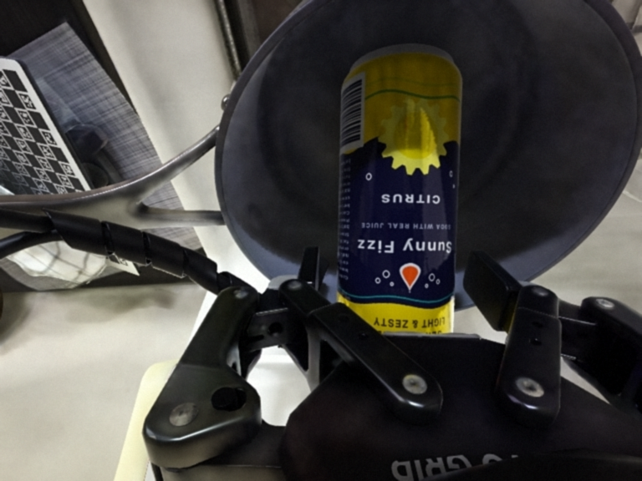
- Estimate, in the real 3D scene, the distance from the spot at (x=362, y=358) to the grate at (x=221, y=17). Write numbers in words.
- eight inches
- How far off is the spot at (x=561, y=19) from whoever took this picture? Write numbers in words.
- five inches
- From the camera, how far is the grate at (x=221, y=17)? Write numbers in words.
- eight inches
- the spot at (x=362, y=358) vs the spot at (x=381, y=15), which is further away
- the spot at (x=381, y=15)
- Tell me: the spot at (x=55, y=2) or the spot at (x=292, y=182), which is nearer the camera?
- the spot at (x=292, y=182)
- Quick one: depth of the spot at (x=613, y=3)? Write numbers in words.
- seven inches
